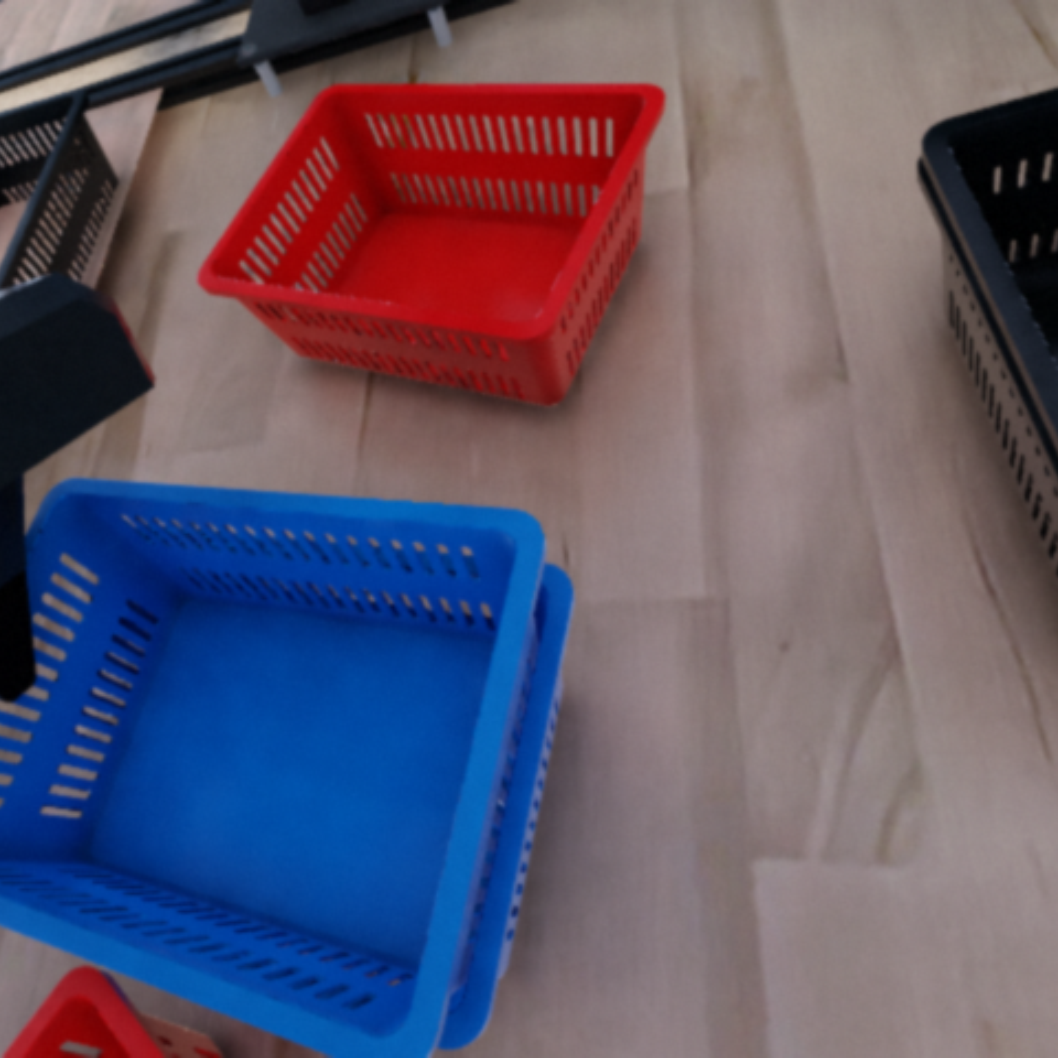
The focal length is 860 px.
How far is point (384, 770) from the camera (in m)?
0.24
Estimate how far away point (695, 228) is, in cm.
34.7
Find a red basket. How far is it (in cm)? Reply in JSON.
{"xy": [459, 316], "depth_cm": 28.2}
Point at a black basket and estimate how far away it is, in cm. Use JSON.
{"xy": [71, 104], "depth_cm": 46.0}
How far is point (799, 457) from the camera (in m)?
0.28
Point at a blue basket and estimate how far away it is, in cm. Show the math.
Pixel: (521, 818)
Edges: (463, 1046), (568, 575)
Size in the image = √((568 - 463)² + (1046 - 575)²) = 483 px
Physical size ≈ 11.0 cm
Depth = focal length · physical size / size in the image = 860 · 11.0 / 483 = 19.6 cm
